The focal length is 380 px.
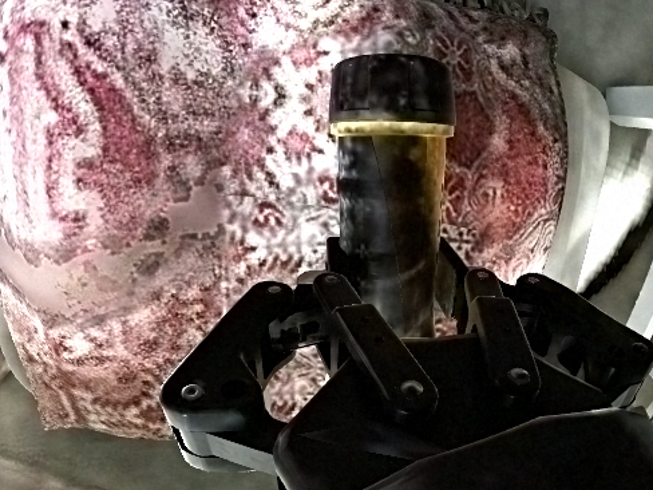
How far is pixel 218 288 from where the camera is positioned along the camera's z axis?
0.224 metres

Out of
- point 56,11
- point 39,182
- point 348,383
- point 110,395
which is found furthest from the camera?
point 110,395

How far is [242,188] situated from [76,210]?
93 millimetres

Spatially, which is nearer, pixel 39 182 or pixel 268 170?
pixel 39 182

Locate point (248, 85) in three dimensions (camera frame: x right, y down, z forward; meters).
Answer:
(-0.044, -0.089, 0.198)

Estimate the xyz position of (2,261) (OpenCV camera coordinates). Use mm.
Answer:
(-182, 12, 162)

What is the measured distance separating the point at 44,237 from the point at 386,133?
0.163 m

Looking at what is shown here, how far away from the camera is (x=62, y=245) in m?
0.156

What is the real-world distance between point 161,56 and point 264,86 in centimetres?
6.4

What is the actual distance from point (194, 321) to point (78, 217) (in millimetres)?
97

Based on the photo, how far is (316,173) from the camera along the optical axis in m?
0.214

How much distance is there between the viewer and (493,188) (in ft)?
0.685

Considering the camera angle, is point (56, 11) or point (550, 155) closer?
point (56, 11)

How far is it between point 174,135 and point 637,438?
0.203m

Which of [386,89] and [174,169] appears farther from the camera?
[174,169]

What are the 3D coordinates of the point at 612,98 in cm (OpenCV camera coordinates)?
(25.9, -12.9, 26.1)

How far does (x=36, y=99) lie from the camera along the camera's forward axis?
0.123 meters

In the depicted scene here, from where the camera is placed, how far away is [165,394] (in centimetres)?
7.8

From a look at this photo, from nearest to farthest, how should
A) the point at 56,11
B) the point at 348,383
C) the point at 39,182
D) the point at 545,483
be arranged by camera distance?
the point at 545,483 < the point at 348,383 < the point at 56,11 < the point at 39,182

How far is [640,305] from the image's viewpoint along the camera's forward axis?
21.6 centimetres

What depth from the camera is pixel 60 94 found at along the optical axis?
12.8 centimetres

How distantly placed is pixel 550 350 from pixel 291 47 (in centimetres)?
19.5

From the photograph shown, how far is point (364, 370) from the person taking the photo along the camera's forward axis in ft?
0.279
